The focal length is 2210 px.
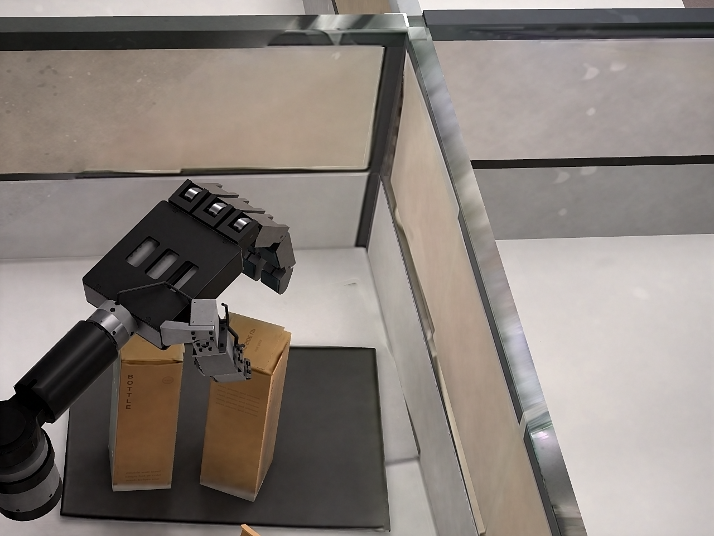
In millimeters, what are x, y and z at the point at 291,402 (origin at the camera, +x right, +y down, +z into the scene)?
(-73, 150, 2460)

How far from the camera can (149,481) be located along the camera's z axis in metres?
2.34

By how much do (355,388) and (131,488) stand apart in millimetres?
293

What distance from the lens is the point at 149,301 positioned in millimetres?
2070

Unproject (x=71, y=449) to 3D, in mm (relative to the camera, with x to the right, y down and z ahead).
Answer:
(-308, 195, 2377)

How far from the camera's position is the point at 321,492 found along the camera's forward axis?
2379 mm

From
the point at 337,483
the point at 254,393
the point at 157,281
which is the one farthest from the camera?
the point at 337,483

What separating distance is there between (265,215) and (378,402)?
0.38 meters

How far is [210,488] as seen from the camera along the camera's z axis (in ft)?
7.76

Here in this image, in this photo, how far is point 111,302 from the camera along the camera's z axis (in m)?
2.07

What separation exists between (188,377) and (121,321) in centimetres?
41.6

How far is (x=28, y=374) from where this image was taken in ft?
6.63

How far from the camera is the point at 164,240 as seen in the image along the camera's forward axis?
211.1 cm

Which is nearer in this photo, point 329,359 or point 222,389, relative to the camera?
point 222,389

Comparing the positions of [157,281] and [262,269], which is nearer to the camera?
[157,281]

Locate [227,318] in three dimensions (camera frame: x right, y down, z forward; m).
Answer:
(-0.123, 0.048, 2.087)

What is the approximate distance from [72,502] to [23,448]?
35.4 centimetres

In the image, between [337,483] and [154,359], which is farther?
[337,483]

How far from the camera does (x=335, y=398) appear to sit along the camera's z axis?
8.106ft

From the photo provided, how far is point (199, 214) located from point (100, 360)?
0.18 metres

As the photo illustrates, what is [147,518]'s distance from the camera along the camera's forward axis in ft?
7.63

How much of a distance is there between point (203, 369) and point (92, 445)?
327 millimetres

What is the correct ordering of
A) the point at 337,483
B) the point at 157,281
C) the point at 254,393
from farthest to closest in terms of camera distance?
1. the point at 337,483
2. the point at 254,393
3. the point at 157,281
